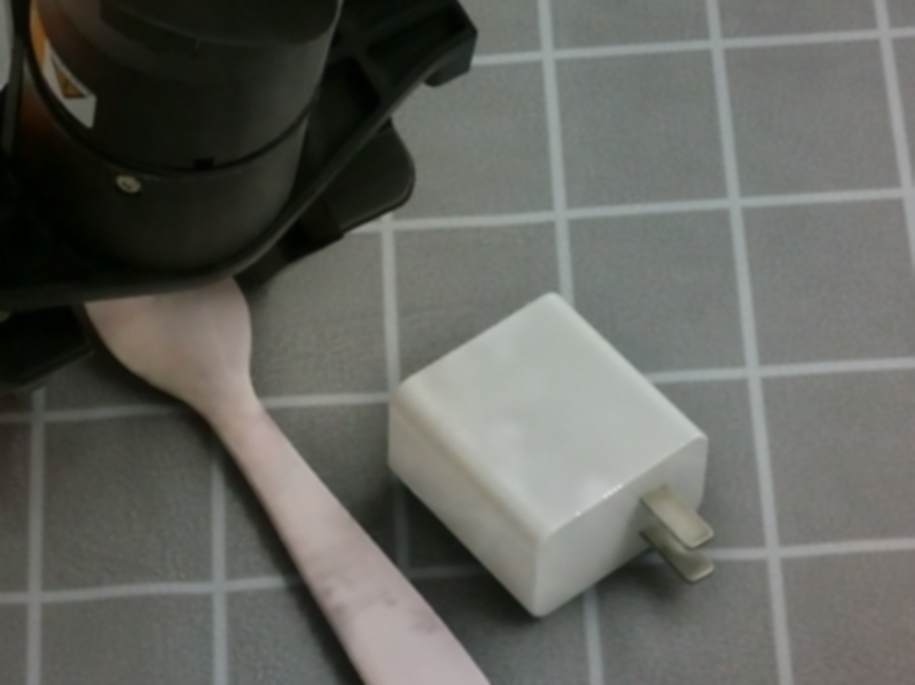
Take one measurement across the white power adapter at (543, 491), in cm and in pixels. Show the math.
Physical size ≈ 5.1 cm
Edge pixels: (476, 556), (652, 386)
Size in the image = √((652 − 476)² + (556 − 386)²) = 245 px
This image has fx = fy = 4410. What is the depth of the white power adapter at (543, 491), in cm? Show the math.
Distance from the camera = focal length × physical size / size in the image = 4410 × 5.1 / 245 = 91.8 cm
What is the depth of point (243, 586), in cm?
92.8
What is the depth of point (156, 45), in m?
0.787
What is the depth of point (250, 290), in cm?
97.8
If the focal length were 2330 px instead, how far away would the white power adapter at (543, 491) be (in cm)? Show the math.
Distance from the camera = focal length × physical size / size in the image = 2330 × 5.1 / 245 = 48.5 cm
